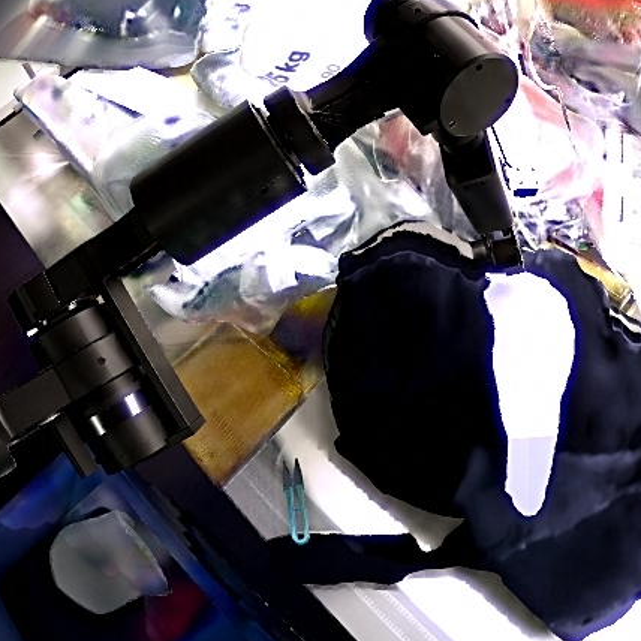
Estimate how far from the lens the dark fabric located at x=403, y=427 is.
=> 66.1 cm
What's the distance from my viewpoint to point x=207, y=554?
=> 104.0 cm
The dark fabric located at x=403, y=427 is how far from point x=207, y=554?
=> 58.3 cm
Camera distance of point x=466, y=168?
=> 46.8 cm
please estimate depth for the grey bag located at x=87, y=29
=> 164.1 cm
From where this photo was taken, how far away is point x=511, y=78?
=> 31.0 cm
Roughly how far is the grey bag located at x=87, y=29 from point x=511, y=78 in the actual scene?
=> 178.2 cm
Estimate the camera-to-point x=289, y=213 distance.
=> 83.1 cm
